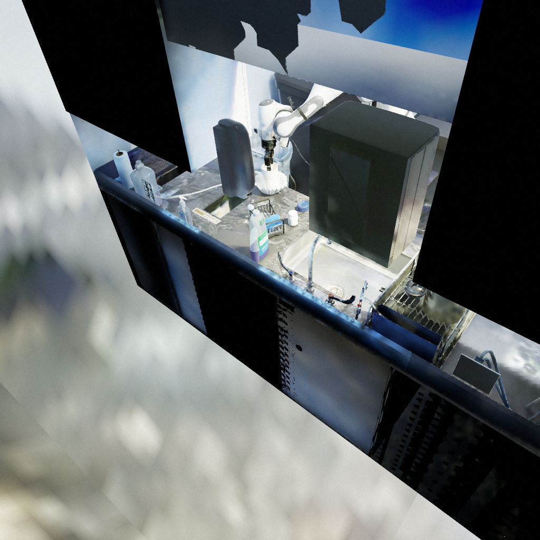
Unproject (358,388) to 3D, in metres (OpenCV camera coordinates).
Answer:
(0.381, 0.510, 1.913)

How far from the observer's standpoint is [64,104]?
217.4 centimetres

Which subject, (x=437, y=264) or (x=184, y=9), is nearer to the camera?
(x=437, y=264)

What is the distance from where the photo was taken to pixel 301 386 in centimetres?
229.5

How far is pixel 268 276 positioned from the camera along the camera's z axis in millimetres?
1855

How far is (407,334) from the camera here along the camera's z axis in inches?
60.30

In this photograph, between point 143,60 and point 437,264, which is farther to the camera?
point 143,60

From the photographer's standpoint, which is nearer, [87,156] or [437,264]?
[437,264]

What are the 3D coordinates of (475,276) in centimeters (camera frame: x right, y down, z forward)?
(52.1, 1.5, 113.2)

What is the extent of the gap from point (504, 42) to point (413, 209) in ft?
1.875

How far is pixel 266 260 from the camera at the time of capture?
204.1cm

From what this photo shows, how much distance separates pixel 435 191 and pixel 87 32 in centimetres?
142.3

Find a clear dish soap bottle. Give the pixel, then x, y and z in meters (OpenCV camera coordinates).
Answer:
[258, 222], at (-0.048, -0.199, 1.886)

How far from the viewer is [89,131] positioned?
7.716 ft

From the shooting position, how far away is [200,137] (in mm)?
1710

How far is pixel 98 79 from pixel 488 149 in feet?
5.089

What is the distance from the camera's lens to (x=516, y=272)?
1.048m

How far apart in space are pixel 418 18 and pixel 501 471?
2.016 meters
